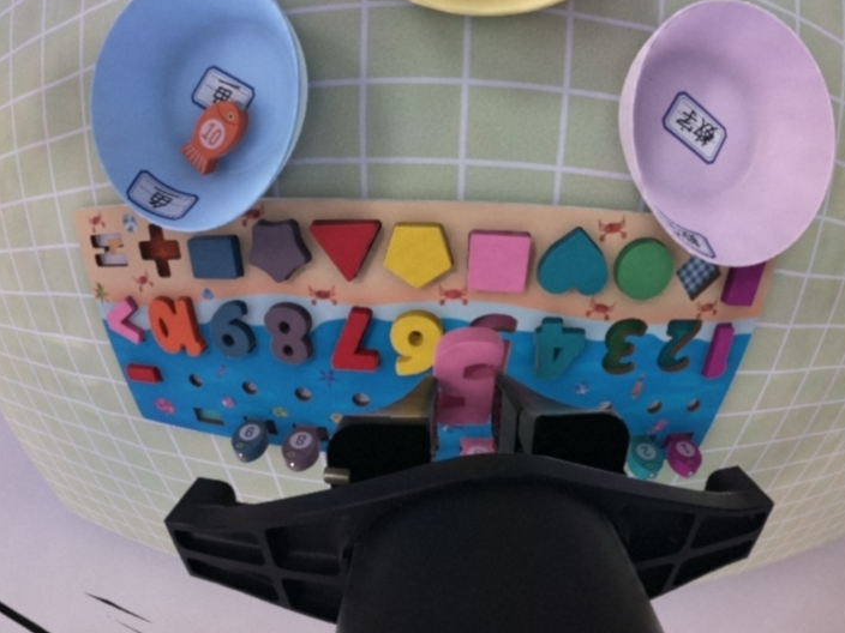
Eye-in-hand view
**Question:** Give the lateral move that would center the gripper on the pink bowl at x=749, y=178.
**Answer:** right 0.159 m

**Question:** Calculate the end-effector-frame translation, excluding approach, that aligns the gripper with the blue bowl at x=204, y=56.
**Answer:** left 0.130 m, up 0.160 m

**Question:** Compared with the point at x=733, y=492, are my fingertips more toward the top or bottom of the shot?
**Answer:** top

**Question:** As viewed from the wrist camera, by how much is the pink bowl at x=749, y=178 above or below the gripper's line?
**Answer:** up 0.101 m

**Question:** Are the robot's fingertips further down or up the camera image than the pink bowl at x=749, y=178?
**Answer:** down

